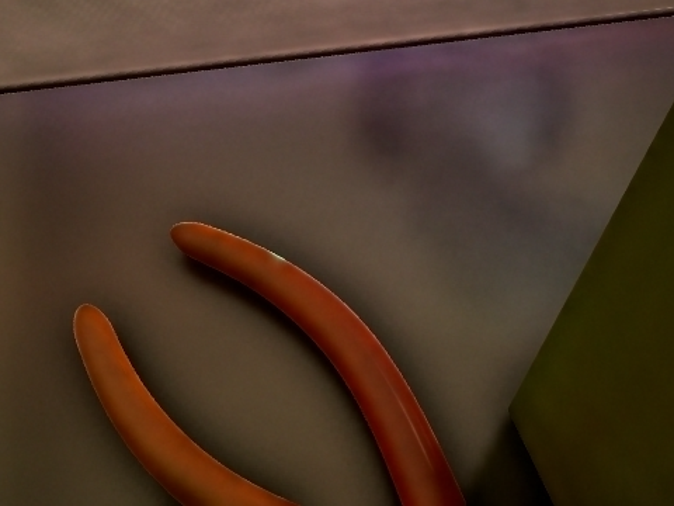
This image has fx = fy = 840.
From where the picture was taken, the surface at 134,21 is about 21.8 cm away.
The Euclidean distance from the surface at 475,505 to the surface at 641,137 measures 9.4 cm.
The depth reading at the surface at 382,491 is 16.1 cm.
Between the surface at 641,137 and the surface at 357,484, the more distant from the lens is the surface at 641,137.
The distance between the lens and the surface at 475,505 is 16.0 cm.
